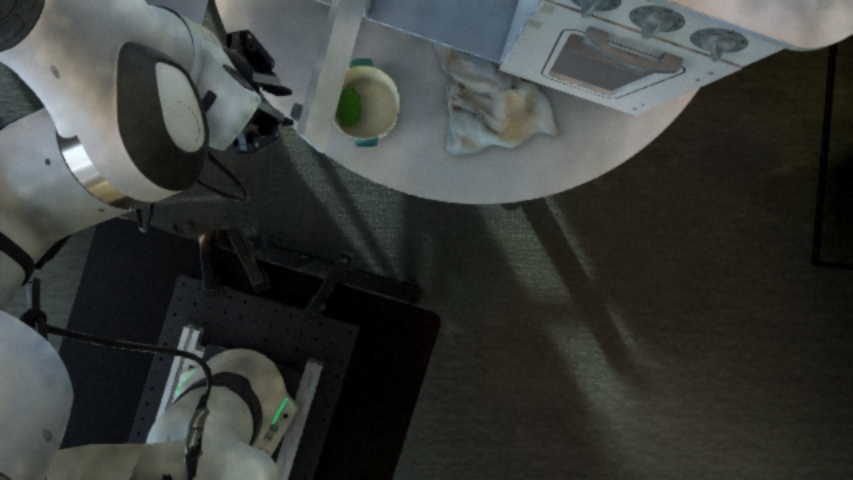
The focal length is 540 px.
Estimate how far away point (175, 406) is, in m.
0.646
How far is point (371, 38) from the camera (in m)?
0.975
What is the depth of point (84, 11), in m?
0.360
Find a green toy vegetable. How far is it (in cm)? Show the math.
Location: (349, 98)
Edge pixels: (349, 85), (349, 126)
Size in pixels = 126 - 85 = 41 px
Actual size ≈ 7.2 cm
Distance = focal length · actual size / size in pixels = 540 · 7.2 / 41 = 94.8 cm
